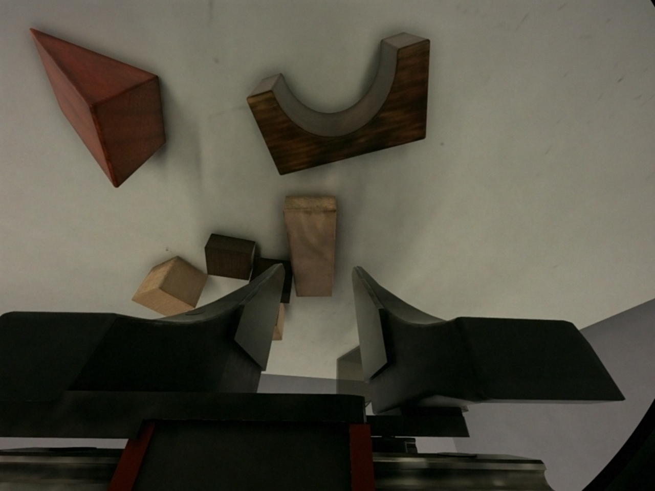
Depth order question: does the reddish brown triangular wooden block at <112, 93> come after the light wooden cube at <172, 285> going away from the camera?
no
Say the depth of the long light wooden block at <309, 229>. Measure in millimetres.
141 millimeters
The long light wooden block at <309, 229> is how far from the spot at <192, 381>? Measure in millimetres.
95 millimeters
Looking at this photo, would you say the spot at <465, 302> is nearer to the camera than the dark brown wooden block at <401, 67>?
no
